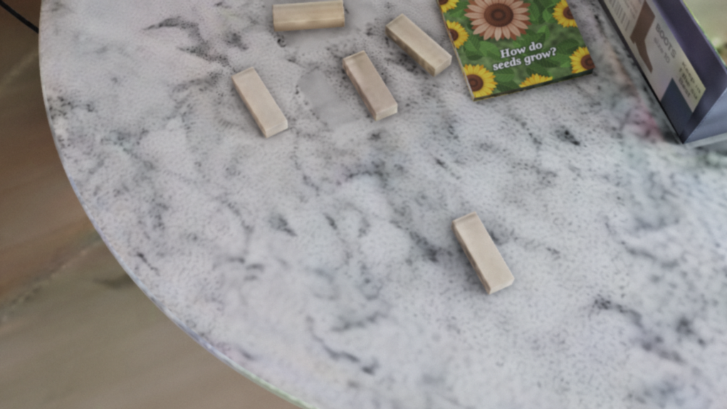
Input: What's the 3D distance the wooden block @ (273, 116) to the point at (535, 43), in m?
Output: 0.286
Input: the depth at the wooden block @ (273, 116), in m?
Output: 0.852
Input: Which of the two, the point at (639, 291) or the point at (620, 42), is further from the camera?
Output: point at (620, 42)
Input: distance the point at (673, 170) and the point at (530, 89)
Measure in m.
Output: 0.163
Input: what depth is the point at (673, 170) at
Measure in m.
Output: 0.848
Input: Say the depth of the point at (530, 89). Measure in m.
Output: 0.889
